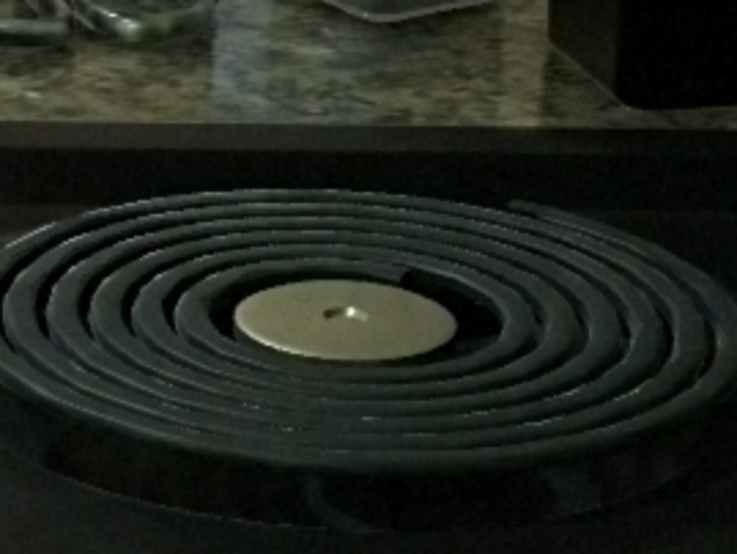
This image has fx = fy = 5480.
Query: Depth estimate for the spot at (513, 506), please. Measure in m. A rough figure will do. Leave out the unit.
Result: 1.2
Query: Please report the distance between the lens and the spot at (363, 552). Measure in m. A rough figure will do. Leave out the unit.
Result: 1.1
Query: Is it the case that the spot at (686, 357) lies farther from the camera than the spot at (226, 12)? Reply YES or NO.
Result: NO.
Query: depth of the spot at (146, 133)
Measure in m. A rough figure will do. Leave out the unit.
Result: 1.3
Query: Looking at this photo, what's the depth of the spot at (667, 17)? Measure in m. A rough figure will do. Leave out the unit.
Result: 1.5
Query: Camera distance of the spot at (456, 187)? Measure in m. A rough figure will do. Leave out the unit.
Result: 1.3
